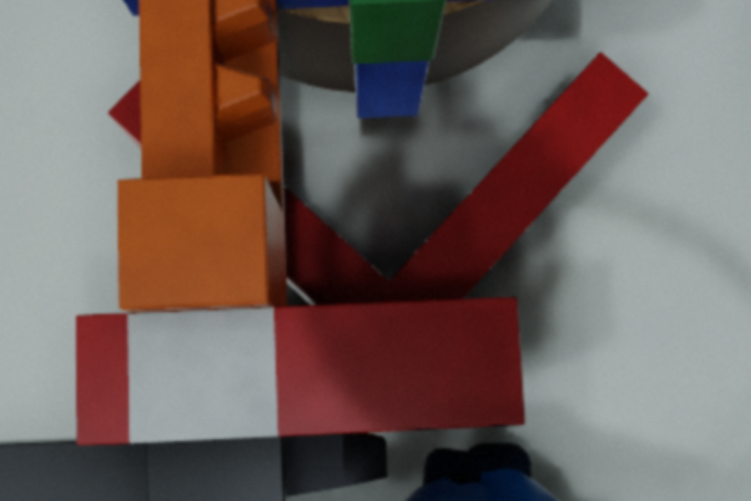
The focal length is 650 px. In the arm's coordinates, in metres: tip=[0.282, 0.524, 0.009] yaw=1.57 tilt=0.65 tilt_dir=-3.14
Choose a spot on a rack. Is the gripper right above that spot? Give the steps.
Rack: pixel (214, 166)
Where the gripper would land: (381, 470)
Gap right in the image ≈ -0.023 m
Gap up in the image ≈ 0.047 m
Image right, in the arm's axes = (cos(yaw), sin(yaw)) = (cos(1.57), sin(1.57)) = (0.001, 1.000)
Image up, in the arm's axes = (-sin(yaw), cos(yaw)) = (-1.000, 0.001)
Move = gap right * image right + gap up * image up = -0.023 * (0.001, 1.000) + 0.047 * (-1.000, 0.001) = (-0.047, -0.023) m
Target = tip + move = (0.282, 0.524) + (-0.047, -0.023) = (0.235, 0.501) m
Length of the move = sqrt((-0.047)^2 + (-0.023)^2) = 0.052 m
Lined up (within 0.02 m)? 0.052 >= 0.02, so no
